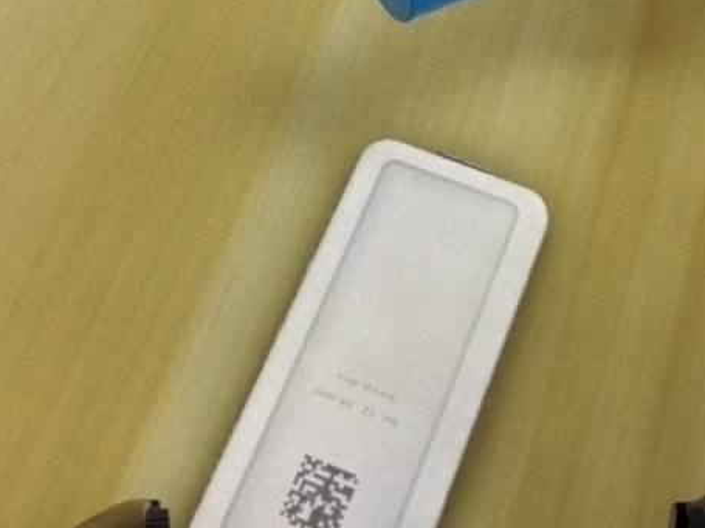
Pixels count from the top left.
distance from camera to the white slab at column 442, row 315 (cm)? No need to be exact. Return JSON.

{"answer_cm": 21}

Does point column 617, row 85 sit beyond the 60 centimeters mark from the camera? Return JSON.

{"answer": false}

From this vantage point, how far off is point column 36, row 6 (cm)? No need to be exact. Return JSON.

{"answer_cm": 26}

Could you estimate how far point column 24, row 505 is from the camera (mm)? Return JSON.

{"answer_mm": 211}

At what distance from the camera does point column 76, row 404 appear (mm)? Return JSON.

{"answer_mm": 219}

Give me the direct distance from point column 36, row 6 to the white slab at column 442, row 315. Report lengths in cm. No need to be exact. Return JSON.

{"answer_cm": 14}

